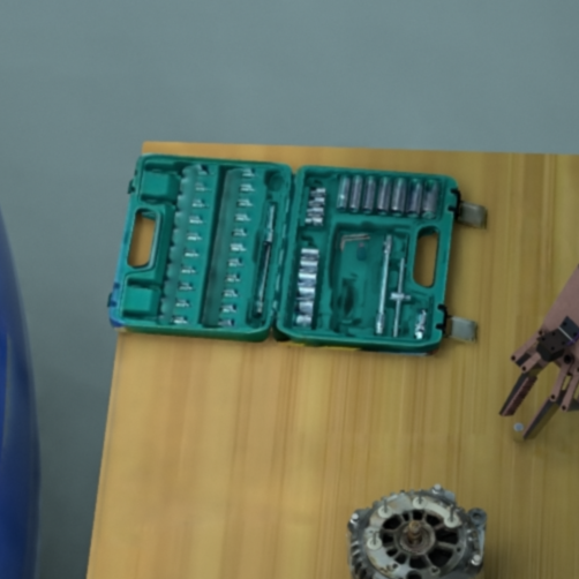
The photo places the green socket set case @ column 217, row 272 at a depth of 386 centimetres.
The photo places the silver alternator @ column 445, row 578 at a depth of 346 centimetres.
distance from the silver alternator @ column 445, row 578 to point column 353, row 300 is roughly 48 centimetres
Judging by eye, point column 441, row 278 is 382 centimetres from the camera.
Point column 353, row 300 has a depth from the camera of 382 centimetres.
